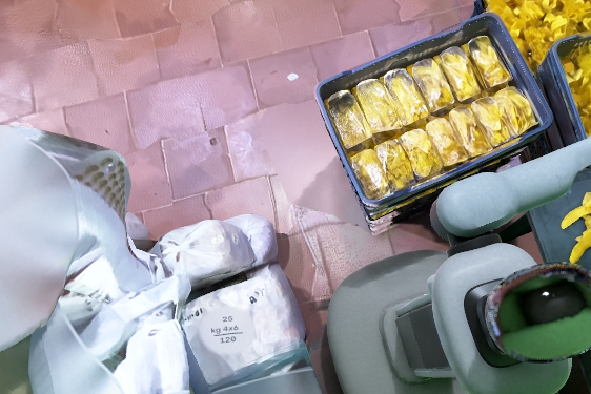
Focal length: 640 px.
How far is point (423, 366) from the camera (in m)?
1.757
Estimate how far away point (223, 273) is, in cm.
212.5
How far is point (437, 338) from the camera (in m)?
1.569
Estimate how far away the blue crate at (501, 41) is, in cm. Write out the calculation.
Physical span: about 60.8 cm
Edges: (338, 154), (528, 68)
Span in pixels = sqrt((528 - 338)^2 + (154 - 68)^2) = 209 px
Depth = focal length * physical span / span in pixels = 640 * 60.8 / 209 = 186.2 cm
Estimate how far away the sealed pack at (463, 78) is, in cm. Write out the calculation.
Physical span: about 17.0 cm
Edges: (448, 48), (472, 96)
Span in pixels = sqrt((472 - 448)^2 + (96 - 48)^2) = 54 px
Depth = focal length * physical span / span in pixels = 640 * 17.0 / 54 = 201.5 cm
